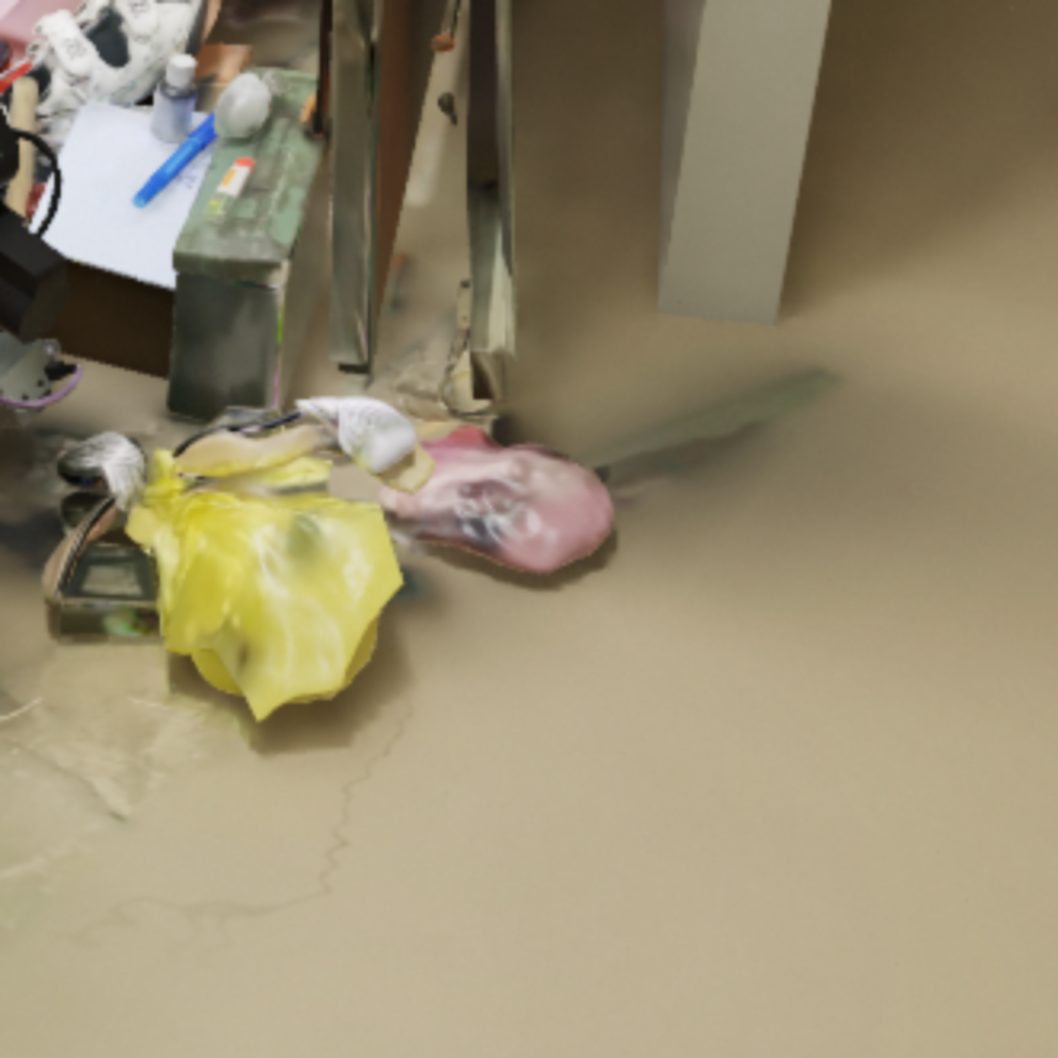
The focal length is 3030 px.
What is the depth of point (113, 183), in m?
2.491
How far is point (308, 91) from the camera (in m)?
2.501
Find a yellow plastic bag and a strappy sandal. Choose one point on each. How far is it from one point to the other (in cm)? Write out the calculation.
Yellow plastic bag: pixel (282, 567), depth ≈ 211.1 cm
Strappy sandal: pixel (145, 11), depth ≈ 254.7 cm
Offset across the image ≈ 42.2 cm
Depth offset = 254.7 - 211.1 = 43.6 cm
Straight-line distance = √(offset across the image² + depth offset²) = √(42.2² + 43.6²) = 60.7 cm
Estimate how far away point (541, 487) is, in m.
2.298
